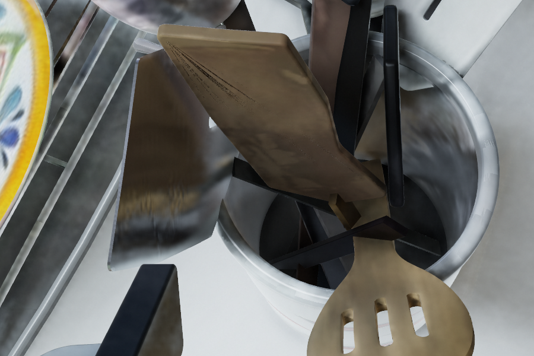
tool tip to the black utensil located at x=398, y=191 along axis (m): 0.19
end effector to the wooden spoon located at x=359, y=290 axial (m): 0.13
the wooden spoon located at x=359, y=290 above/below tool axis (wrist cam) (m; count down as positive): 0.08
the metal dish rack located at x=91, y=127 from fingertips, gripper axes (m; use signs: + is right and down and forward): -0.17, 0.08, 0.35
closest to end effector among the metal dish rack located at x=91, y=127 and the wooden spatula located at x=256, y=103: wooden spatula
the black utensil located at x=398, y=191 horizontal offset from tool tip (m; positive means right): 0.02
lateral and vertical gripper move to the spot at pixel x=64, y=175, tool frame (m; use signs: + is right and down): -0.19, 0.11
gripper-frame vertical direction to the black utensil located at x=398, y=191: down
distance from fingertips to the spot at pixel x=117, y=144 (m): 0.42
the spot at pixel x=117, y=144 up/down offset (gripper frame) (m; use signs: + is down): 0.10
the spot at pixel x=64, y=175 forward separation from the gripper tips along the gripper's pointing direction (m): 0.33
